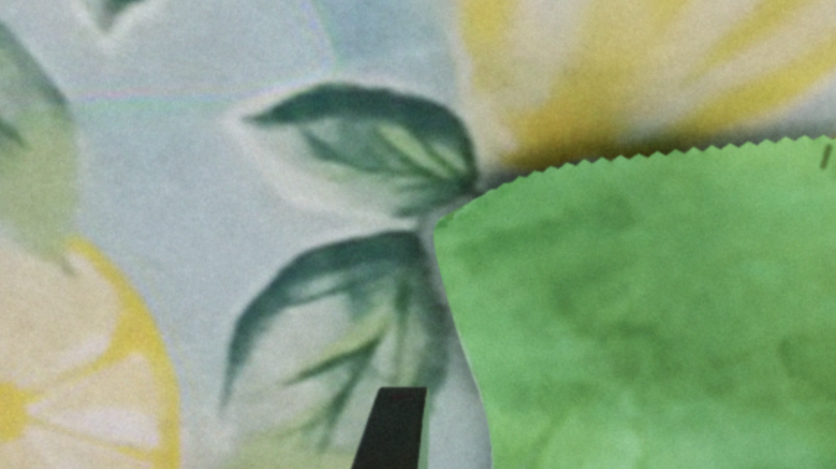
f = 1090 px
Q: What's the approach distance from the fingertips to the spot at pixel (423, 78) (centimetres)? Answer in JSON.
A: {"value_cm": 1.7}
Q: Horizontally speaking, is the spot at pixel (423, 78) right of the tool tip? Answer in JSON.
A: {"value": false}
